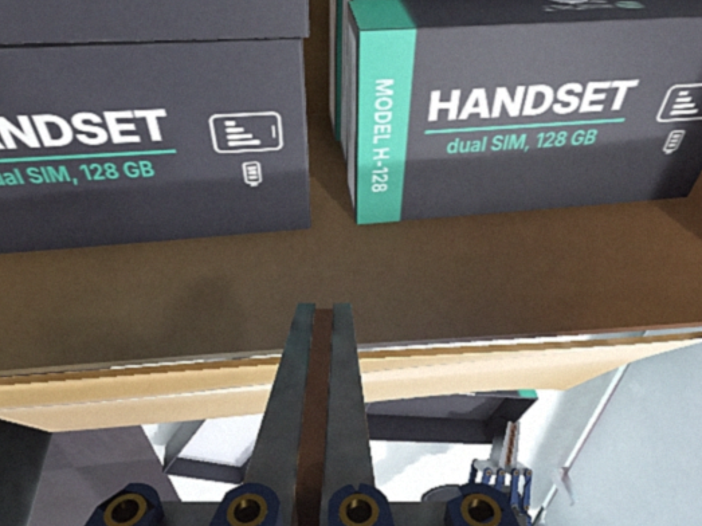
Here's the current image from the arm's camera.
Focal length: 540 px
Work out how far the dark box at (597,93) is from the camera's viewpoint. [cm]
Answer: 26.3
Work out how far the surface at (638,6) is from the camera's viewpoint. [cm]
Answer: 25.2
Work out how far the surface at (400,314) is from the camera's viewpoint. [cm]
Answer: 25.3
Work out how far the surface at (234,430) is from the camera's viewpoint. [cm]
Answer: 63.9
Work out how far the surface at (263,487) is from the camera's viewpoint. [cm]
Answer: 8.5
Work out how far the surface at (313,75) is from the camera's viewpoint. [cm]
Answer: 36.7
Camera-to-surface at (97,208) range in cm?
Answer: 27.1
